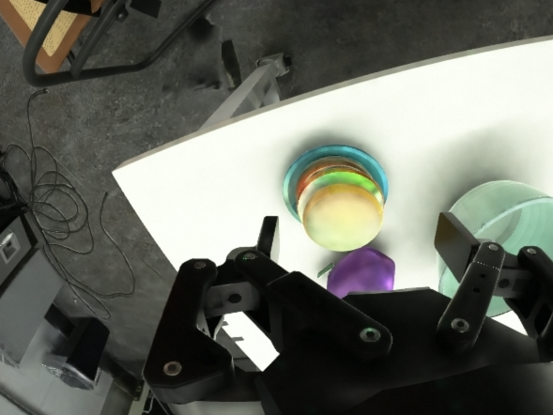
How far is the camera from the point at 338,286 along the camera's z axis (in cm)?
31.3

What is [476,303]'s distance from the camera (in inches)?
2.99

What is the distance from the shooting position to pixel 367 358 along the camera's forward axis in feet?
0.223

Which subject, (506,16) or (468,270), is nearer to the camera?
(468,270)

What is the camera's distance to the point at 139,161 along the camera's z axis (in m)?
0.297

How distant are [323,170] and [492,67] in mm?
184

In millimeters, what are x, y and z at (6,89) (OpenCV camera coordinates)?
(-1320, -529, 1036)

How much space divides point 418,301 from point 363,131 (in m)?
0.199

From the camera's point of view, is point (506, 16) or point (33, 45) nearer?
point (33, 45)

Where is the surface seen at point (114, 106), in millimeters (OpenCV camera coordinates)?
(-643, -383, 1071)

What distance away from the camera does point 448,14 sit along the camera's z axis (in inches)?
30.84

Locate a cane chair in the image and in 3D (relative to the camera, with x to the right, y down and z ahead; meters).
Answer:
[12, 17], at (-0.683, -0.459, 0.486)

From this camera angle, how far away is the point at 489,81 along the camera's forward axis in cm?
22.0

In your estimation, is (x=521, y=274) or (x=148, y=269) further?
(x=148, y=269)

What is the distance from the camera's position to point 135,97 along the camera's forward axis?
3.432 ft

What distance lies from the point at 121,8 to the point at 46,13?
18.1cm

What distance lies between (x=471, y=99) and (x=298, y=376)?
0.897 ft

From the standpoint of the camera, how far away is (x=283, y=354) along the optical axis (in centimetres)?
7.8
